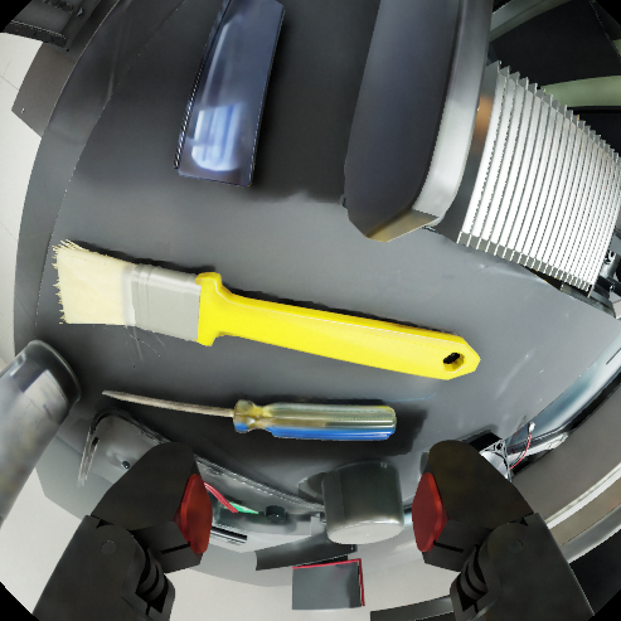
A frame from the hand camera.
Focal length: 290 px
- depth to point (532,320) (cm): 11.3
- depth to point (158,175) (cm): 8.6
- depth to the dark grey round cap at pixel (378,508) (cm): 13.2
